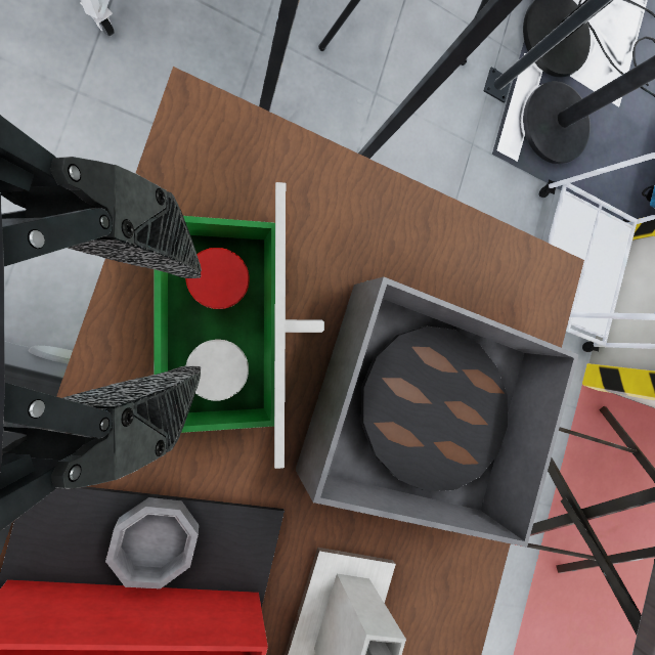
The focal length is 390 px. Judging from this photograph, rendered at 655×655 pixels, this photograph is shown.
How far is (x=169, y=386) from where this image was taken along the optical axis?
0.155 meters

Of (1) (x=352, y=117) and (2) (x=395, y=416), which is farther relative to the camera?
(1) (x=352, y=117)

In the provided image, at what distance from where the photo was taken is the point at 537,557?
1503 millimetres

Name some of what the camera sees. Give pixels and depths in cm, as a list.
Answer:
- white metal rack [597,303]: 144.0 cm
- dark grey round disc [431,399]: 32.2 cm
- red disc [219,276]: 25.5 cm
- post [543,115]: 143.9 cm
- light grey container [340,617]: 28.9 cm

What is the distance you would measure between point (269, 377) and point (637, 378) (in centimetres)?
157.1

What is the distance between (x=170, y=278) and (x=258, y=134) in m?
0.128

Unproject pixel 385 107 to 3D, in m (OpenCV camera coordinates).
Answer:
(0.192, -0.728, 1.299)

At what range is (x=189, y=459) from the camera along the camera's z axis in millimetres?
287

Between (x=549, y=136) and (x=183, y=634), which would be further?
(x=549, y=136)

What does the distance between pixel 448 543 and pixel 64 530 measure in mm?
303

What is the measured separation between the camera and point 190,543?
27.1cm

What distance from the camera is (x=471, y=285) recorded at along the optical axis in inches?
13.88

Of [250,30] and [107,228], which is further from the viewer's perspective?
[250,30]

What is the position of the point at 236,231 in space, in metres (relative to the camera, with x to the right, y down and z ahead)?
(-0.063, -0.066, 0.270)

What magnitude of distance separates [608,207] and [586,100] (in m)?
0.377

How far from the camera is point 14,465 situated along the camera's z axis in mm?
97

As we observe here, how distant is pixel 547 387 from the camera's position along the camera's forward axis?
0.328 m

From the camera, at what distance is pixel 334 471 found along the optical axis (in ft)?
1.025
